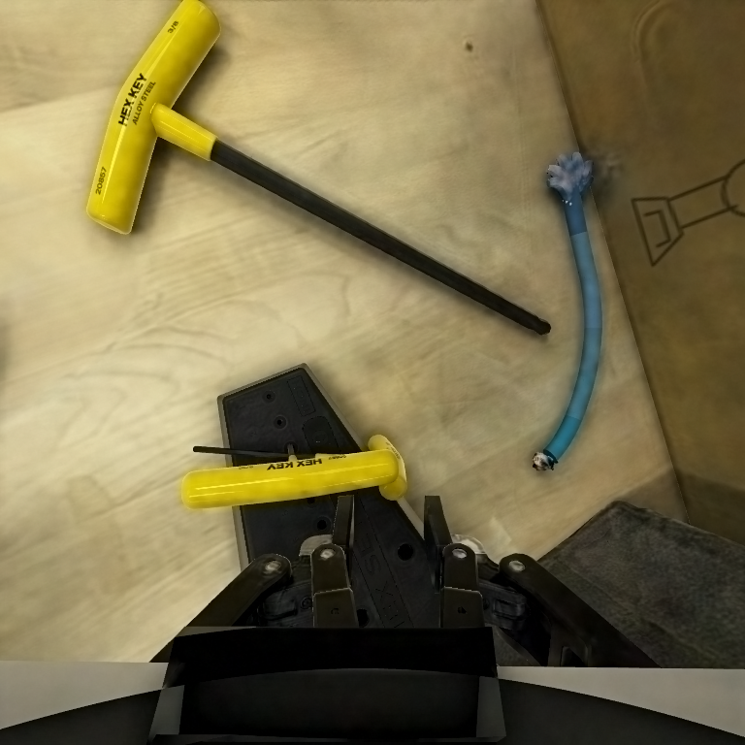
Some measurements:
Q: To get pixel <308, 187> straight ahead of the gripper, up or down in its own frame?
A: up
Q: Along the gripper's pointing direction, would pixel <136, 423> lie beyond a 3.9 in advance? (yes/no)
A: no
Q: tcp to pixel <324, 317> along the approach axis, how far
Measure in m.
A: 0.093 m
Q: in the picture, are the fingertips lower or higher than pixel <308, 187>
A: lower
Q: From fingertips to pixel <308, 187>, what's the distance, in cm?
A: 19.7 cm
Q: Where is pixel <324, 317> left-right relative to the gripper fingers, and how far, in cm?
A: left by 3.8 cm
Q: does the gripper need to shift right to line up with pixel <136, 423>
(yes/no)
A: no
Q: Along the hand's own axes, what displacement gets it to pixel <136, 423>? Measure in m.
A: left by 0.142 m, up by 0.025 m, forward by 0.050 m
